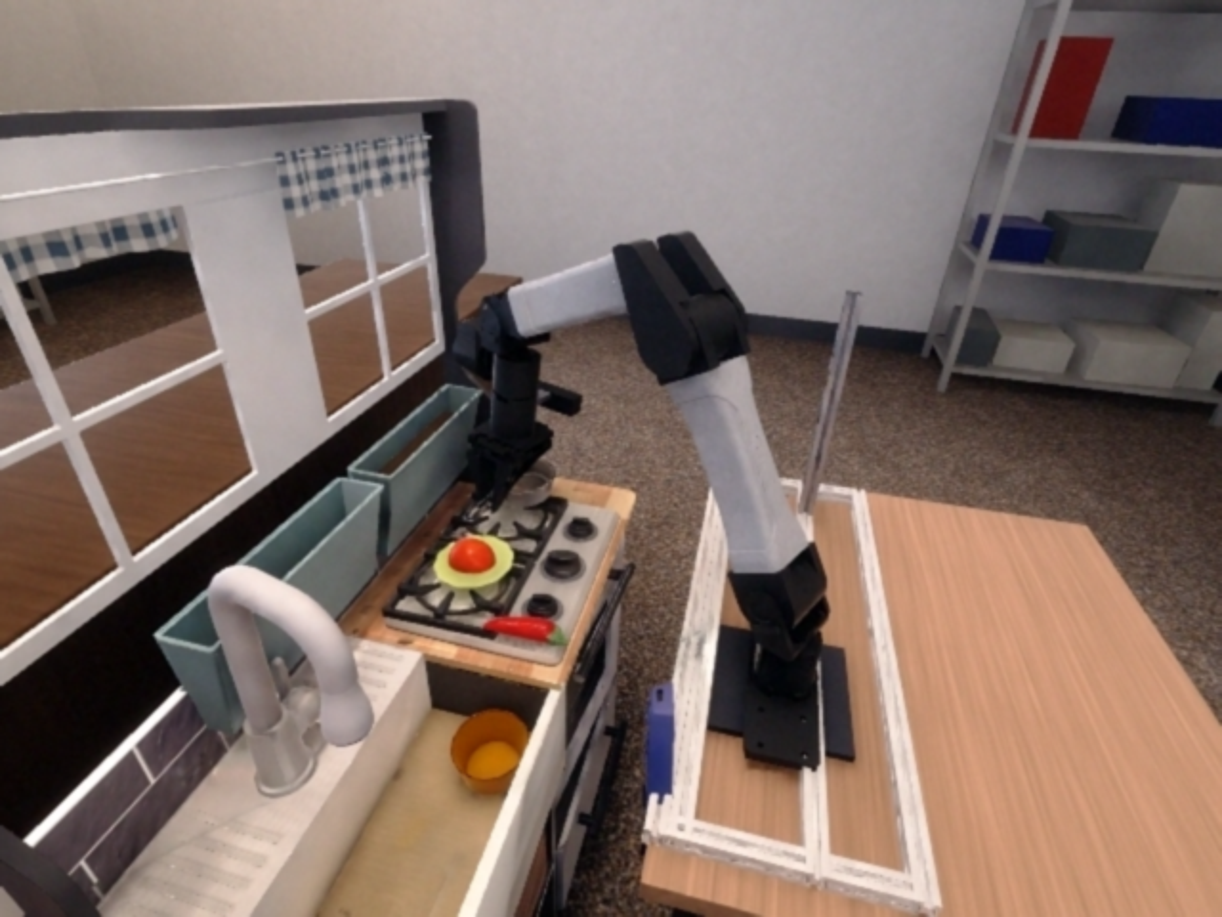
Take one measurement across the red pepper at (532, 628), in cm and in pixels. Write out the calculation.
True span ≈ 8.2 cm
Opposite edges: (490, 619), (563, 635)
Span in pixels = sqrt((563 - 490)^2 + (635 - 619)^2) = 75 px
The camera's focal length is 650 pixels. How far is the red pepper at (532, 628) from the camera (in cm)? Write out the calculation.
Distance = focal length * true span / span in pixels = 650 * 8.2 / 75 = 71.1 cm
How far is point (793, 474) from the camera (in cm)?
208.5
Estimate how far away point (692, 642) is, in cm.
71.4
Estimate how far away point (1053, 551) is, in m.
0.914
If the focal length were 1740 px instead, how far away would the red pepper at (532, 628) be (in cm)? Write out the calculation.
Distance = focal length * true span / span in pixels = 1740 * 8.2 / 75 = 190.2 cm
